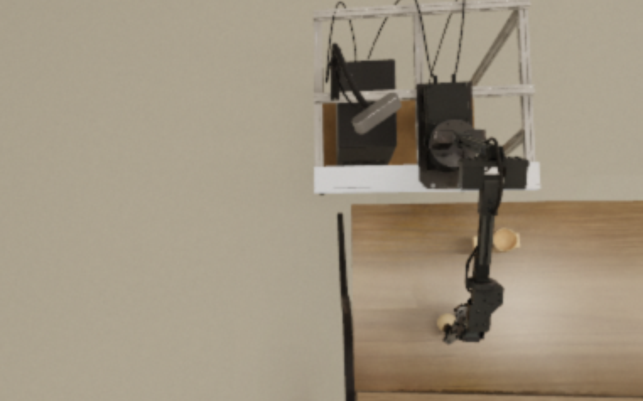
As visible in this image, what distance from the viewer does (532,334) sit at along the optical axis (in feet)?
4.140

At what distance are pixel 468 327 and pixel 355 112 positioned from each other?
0.776 meters

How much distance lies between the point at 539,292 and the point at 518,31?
2.033 feet

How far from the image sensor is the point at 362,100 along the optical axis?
1.028 metres

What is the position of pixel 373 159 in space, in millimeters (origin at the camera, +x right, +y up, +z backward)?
(155, 121, -1732)

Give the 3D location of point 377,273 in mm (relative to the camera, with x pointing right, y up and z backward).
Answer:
(126, -165, -1290)

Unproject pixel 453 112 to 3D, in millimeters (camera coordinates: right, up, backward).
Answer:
(287, 192, -1307)

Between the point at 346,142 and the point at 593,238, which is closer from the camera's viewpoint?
the point at 593,238

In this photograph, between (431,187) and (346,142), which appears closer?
(431,187)

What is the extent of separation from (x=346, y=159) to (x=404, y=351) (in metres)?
0.660

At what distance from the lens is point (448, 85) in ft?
4.324

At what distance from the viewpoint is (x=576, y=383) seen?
124.2 centimetres

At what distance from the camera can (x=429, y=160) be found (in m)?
1.326

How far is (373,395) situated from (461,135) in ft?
1.769

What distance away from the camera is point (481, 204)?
982 millimetres

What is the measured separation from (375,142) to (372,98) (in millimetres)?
239

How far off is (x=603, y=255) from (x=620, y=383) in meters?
0.269

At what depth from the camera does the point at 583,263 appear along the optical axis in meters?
1.288

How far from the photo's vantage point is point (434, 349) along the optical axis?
1258mm

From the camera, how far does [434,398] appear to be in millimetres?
1112
